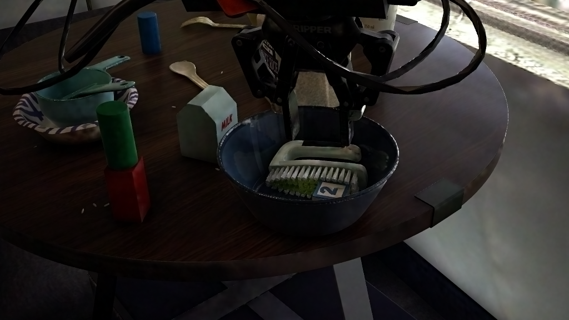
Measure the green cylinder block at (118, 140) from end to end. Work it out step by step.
Real size ≈ 6.5 cm
Endpoints: (110, 101), (125, 169)
Apparent size = √((125 - 110)² + (169 - 101)²) = 70 px
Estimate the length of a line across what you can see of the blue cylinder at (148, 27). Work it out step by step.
Real size ≈ 6.6 cm
Endpoints: (146, 11), (152, 54)
Apparent size = √((152 - 146)² + (54 - 11)²) = 43 px
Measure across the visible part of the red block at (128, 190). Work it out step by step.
Real size ≈ 3.9 cm
Endpoints: (108, 195), (147, 187)
Apparent size = √((147 - 108)² + (195 - 187)²) = 40 px
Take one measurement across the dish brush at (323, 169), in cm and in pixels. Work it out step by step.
Real size ≈ 10.4 cm
Endpoints: (268, 169), (366, 169)
Apparent size = 366 - 268 = 98 px
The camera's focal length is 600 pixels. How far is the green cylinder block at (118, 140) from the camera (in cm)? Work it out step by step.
Depth = focal length × real size / apparent size = 600 × 6.5 / 70 = 55.7 cm
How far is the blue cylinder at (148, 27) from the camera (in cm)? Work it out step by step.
Depth = focal length × real size / apparent size = 600 × 6.6 / 43 = 92.1 cm
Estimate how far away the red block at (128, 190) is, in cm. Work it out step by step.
Depth = focal length × real size / apparent size = 600 × 3.9 / 40 = 58.5 cm
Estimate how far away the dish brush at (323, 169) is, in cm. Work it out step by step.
Depth = focal length × real size / apparent size = 600 × 10.4 / 98 = 63.7 cm
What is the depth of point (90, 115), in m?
0.719
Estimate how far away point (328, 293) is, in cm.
109.4
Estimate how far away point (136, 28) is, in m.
1.054
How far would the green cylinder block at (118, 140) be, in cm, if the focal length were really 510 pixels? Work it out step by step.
Depth = focal length × real size / apparent size = 510 × 6.5 / 70 = 47.4 cm
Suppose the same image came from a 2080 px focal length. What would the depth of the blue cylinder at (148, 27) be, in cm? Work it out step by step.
Depth = focal length × real size / apparent size = 2080 × 6.6 / 43 = 319.3 cm
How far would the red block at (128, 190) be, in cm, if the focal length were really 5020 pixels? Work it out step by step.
Depth = focal length × real size / apparent size = 5020 × 3.9 / 40 = 489.4 cm
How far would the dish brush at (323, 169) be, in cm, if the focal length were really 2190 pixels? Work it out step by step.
Depth = focal length × real size / apparent size = 2190 × 10.4 / 98 = 232.4 cm
